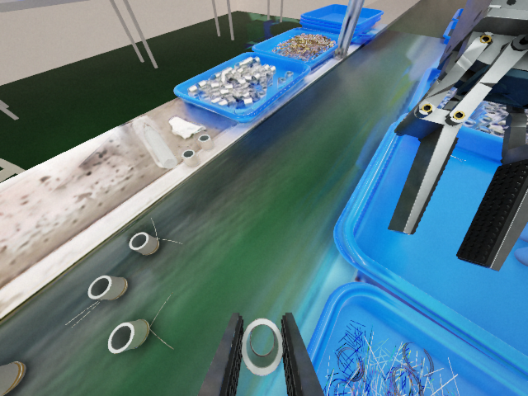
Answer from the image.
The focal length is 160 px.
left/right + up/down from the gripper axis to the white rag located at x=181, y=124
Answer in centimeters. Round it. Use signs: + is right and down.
-20, -29

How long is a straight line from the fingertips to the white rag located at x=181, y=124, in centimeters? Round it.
44

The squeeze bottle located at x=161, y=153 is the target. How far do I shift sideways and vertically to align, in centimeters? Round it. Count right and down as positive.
-20, -19

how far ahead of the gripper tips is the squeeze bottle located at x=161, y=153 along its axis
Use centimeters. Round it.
19

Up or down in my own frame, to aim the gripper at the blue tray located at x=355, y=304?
down

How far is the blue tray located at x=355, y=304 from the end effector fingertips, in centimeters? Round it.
15

